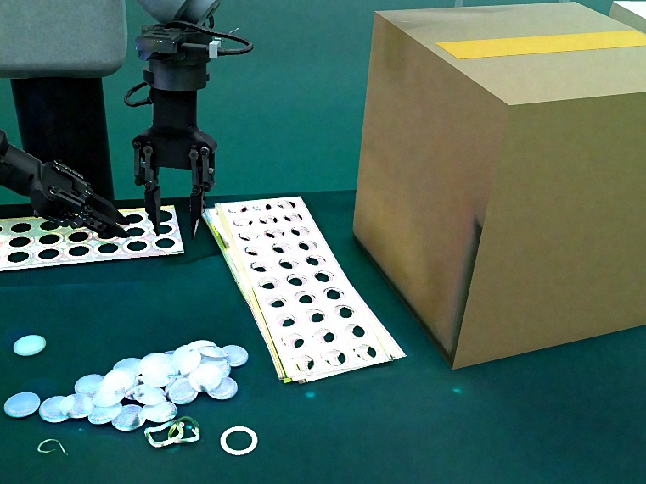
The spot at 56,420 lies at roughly 68.6 centimetres from the camera.
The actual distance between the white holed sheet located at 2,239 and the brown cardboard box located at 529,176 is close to 64.5 centimetres.
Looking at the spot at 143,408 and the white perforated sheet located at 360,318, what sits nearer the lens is the spot at 143,408.
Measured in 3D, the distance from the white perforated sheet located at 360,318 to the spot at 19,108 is 61.6 centimetres.
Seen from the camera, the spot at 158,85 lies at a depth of 78.3 centimetres.
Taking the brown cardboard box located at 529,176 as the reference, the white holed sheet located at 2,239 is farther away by 25.5 centimetres.
